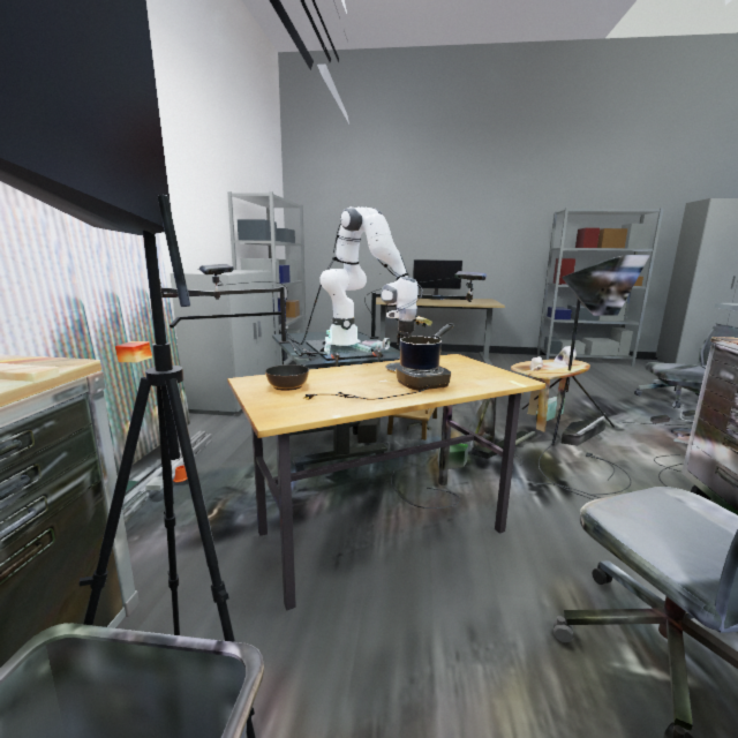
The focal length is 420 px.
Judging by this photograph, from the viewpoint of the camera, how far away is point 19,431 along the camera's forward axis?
3.051ft

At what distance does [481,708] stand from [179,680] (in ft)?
2.80

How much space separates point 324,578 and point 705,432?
200.1 centimetres

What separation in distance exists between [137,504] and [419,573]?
1.41 metres

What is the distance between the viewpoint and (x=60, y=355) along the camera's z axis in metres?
1.85

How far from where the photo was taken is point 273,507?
2.12m

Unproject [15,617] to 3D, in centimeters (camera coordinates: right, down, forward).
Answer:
(-79.9, 56.2, 94.3)

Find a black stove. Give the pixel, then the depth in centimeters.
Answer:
(435, 382), 163.0 centimeters

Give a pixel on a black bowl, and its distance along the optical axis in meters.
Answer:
(292, 381), 1.581 meters

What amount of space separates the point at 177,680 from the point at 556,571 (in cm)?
146.5

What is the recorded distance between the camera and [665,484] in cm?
239.3

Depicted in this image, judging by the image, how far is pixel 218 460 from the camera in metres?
2.60

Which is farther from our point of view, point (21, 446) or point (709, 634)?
point (709, 634)

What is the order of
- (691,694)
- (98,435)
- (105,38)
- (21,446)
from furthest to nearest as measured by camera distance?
(691,694), (98,435), (21,446), (105,38)

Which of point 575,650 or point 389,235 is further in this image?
point 389,235

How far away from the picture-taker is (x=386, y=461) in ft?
8.57

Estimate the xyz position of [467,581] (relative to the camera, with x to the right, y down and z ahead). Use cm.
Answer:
(39.1, 84.4, 165.5)

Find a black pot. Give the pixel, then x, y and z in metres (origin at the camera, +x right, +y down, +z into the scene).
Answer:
[419,352], at (0.193, -0.064, 1.602)

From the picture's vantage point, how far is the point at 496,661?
4.365ft

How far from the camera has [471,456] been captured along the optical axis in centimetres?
270.6
